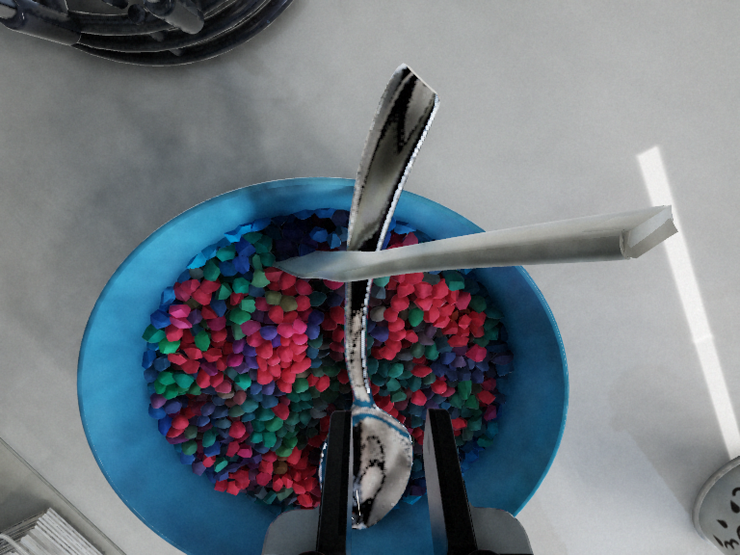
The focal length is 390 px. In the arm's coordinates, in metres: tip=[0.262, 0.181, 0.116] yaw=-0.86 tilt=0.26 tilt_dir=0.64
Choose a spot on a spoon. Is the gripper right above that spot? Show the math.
Spoon: at (408, 103)
Spot straight below the gripper: (382, 357)
Gap right in the picture: about 0.004 m
Gap up in the picture: about 0.093 m
Picture right, in the arm's axes = (cos(yaw), sin(yaw)) = (cos(-0.86), sin(-0.86)) = (0.652, -0.758)
Picture up, in the arm's axes = (-sin(yaw), cos(yaw)) = (0.758, 0.652)
Move = gap right * picture right + gap up * picture up = 0.004 * (0.652, -0.758) + 0.093 * (0.758, 0.652) = (0.073, 0.058) m
Target = tip + move = (0.262, 0.181) + (0.073, 0.058) = (0.335, 0.239) m
Distance to move = sqrt(0.073^2 + 0.058^2) = 0.093 m
Lined up (within 0.02 m)? 0.093 >= 0.02, so no
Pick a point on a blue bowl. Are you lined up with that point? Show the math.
Blue bowl: at (109, 417)
Spot straight below the gripper: (382, 357)
Gap right in the picture: about -0.103 m
Gap up in the picture: about -0.013 m
Picture right, in the arm's axes = (cos(yaw), sin(yaw)) = (cos(-0.86), sin(-0.86)) = (0.652, -0.758)
Picture up, in the arm's axes = (-sin(yaw), cos(yaw)) = (0.758, 0.652)
Move = gap right * picture right + gap up * picture up = -0.103 * (0.652, -0.758) + (-0.013) * (0.758, 0.652) = (-0.077, 0.070) m
Target = tip + move = (0.262, 0.181) + (-0.077, 0.070) = (0.185, 0.251) m
Distance to move = sqrt((-0.077)^2 + 0.070^2) = 0.104 m
Lined up (within 0.02 m)? 0.104 >= 0.02, so no
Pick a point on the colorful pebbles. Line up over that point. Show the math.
Colorful pebbles: at (181, 391)
Spot straight below the gripper: (382, 357)
Gap right in the picture: about -0.083 m
Gap up in the picture: about -0.014 m
Picture right, in the arm's axes = (cos(yaw), sin(yaw)) = (cos(-0.86), sin(-0.86)) = (0.652, -0.758)
Picture up, in the arm's axes = (-sin(yaw), cos(yaw)) = (0.758, 0.652)
Move = gap right * picture right + gap up * picture up = -0.083 * (0.652, -0.758) + (-0.014) * (0.758, 0.652) = (-0.065, 0.054) m
Target = tip + move = (0.262, 0.181) + (-0.065, 0.054) = (0.197, 0.235) m
Distance to move = sqrt((-0.065)^2 + 0.054^2) = 0.085 m
Already lined up (within 0.02 m)? 0.085 >= 0.02, so no
